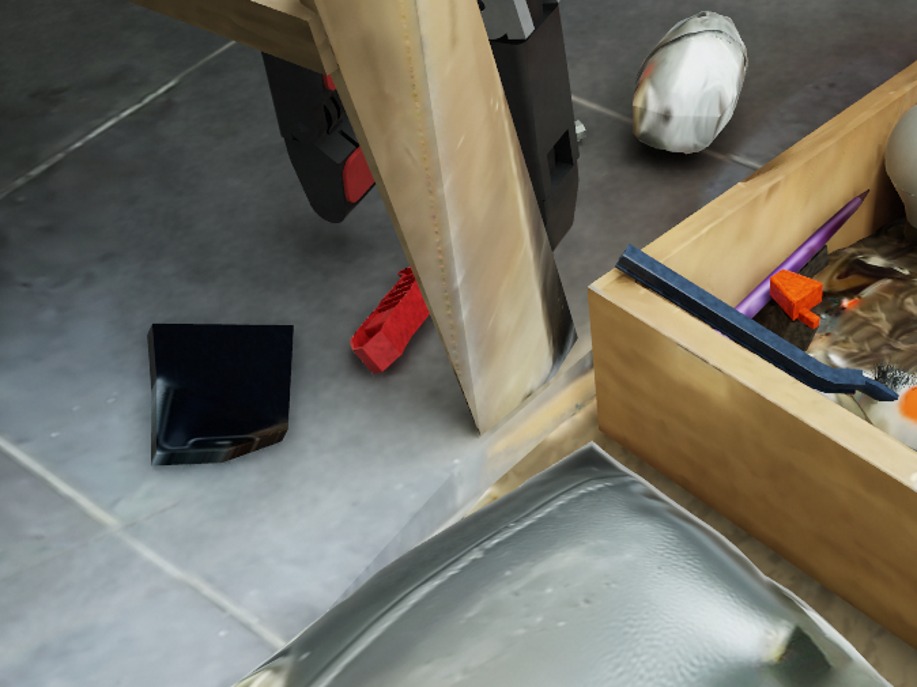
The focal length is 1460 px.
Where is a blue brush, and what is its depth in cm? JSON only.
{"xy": [686, 297], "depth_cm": 70.4}
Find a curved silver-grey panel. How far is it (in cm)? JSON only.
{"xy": [585, 676], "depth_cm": 57.4}
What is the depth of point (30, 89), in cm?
102.6
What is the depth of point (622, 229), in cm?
86.3
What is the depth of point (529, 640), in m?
0.584
